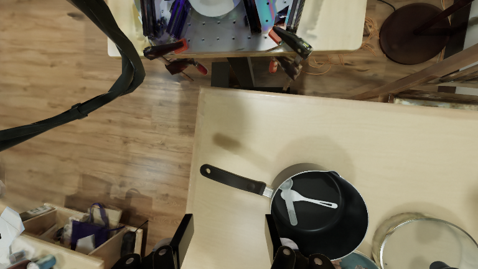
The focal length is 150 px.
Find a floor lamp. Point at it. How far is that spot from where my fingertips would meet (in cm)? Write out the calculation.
Where the fingertips would meet: at (229, 217), depth ~ 15.4 cm
Floor lamp: at (423, 32), depth ~ 97.8 cm
Forward = object depth - fingertip depth = 97.8 - 15.4 = 82.4 cm
Right of the fingertips ~ 121.0 cm
Down from the fingertips ~ -75.1 cm
Distance = sqrt(forward**2 + right**2 + down**2) = sqrt(82.4**2 + 121.0**2 + (-75.1)**2) = 164.5 cm
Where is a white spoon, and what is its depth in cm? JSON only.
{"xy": [295, 195], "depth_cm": 42.0}
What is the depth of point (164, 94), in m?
1.325
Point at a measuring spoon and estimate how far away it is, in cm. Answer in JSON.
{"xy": [286, 188], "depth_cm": 41.6}
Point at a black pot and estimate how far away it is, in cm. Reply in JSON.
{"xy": [350, 226], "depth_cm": 36.2}
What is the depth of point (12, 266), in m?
0.985
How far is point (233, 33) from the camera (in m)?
0.377
